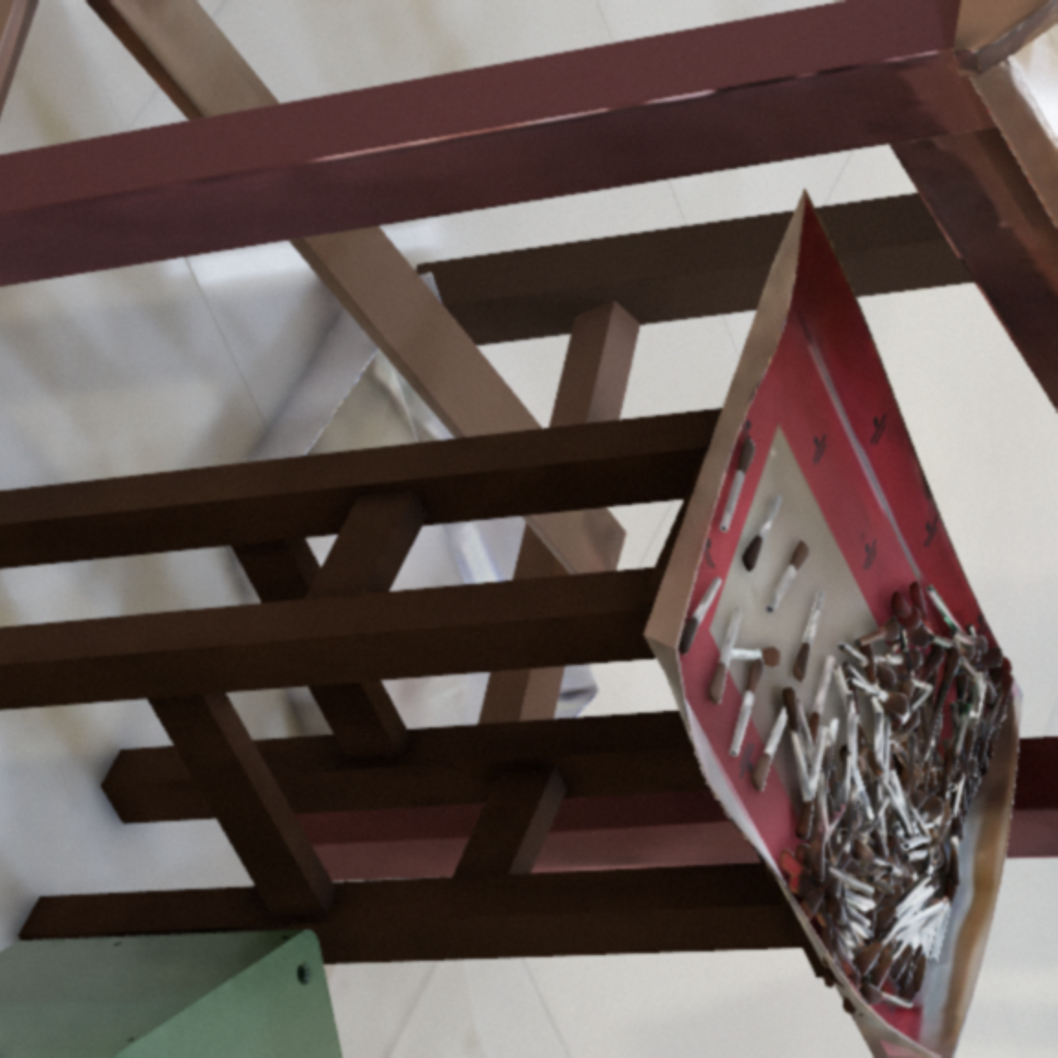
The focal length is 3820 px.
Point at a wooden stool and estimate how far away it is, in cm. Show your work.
Pixel: (366, 629)
Edges: (297, 455), (356, 964)
Size in the image = √((356 - 297)² + (964 - 455)²) = 512 px
Physical size ≈ 28.3 cm
Distance from the camera = focal length · physical size / size in the image = 3820 · 28.3 / 512 = 211.1 cm
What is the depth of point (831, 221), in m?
2.505
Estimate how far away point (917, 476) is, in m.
2.074
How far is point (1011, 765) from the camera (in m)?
2.106
